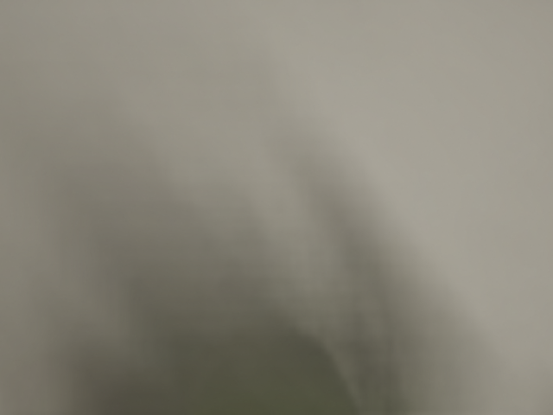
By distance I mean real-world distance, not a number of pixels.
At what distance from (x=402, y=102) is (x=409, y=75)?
0.034 feet

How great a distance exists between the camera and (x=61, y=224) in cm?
19.6

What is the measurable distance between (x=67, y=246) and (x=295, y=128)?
0.082 meters

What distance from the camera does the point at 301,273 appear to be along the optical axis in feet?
0.634

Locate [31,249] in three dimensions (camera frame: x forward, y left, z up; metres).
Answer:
(0.194, 0.077, -0.013)

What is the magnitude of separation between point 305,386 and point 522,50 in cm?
13.5

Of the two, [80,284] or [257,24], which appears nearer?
[80,284]

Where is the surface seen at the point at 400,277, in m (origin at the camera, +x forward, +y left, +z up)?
(0.193, -0.039, -0.022)

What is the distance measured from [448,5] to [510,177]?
2.55 inches

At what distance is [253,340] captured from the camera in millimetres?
188

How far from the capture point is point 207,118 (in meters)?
0.204

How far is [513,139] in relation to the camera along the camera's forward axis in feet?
0.670

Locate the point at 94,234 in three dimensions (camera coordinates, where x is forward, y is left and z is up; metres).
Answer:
(0.195, 0.057, -0.009)

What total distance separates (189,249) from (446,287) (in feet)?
0.268

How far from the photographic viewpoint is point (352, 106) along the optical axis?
0.206 m

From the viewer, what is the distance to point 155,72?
0.208 meters

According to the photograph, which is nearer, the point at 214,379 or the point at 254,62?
the point at 214,379

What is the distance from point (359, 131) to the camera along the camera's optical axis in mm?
204

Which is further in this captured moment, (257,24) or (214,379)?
(257,24)

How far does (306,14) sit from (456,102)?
60 mm

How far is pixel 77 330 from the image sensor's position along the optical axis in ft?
0.618
